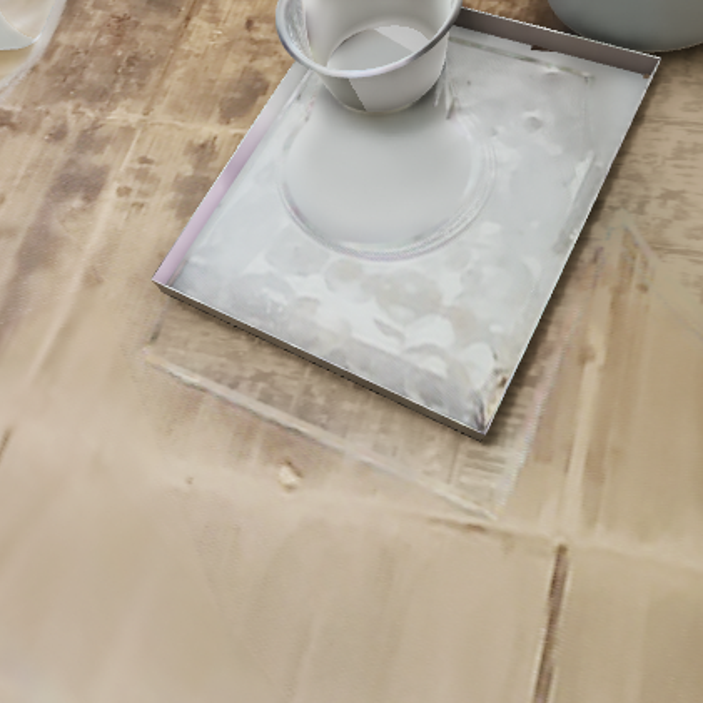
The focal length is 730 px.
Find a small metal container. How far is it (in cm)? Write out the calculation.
Position in the image: (413, 77)
Endpoints: (290, 55), (445, 55)
Size in the image = 445 - 290 = 155 px
Physical size ≈ 12.8 cm
Distance = focal length * physical size / size in the image = 730 * 12.8 / 155 = 60.3 cm
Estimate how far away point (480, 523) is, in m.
0.49
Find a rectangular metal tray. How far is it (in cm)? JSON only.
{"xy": [301, 221], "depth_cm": 59.3}
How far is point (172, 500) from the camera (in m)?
0.53
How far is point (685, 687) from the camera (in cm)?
43.3
